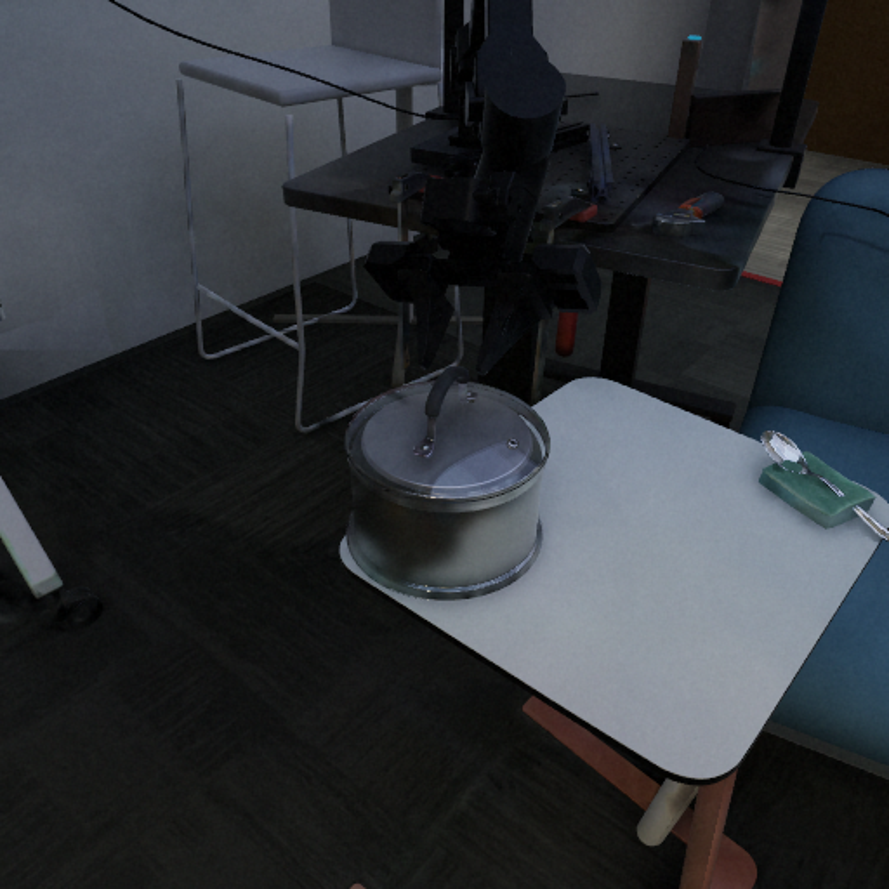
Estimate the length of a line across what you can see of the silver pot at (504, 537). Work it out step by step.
Actual span ≈ 17.0 cm
Edges: (345, 533), (543, 537)
Apparent span = sqrt((543 - 345)^2 + (537 - 533)^2) = 198 px
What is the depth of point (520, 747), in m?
1.23
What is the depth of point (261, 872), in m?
1.06
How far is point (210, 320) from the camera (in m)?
2.42
